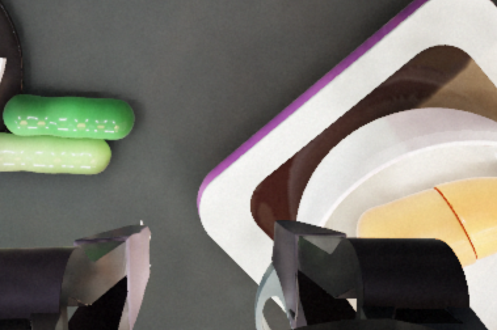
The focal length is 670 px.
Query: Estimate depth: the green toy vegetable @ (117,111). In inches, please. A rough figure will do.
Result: Approx. 12 inches
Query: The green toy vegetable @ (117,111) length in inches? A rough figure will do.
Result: Approx. 2 inches
